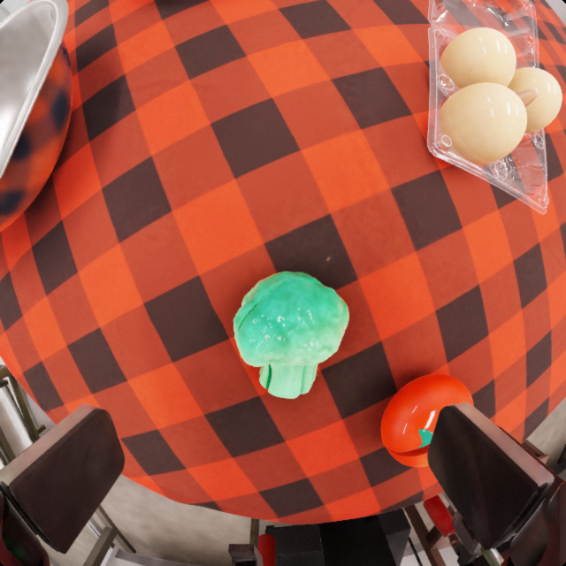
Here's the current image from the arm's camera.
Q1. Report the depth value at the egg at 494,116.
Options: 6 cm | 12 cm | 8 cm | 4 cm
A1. 8 cm

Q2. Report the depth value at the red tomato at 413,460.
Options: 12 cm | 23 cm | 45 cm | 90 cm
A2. 12 cm

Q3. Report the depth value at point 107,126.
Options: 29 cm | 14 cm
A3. 14 cm

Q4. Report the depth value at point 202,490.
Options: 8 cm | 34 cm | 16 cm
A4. 16 cm

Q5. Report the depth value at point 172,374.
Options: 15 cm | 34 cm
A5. 15 cm

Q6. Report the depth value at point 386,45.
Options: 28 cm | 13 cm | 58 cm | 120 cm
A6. 13 cm

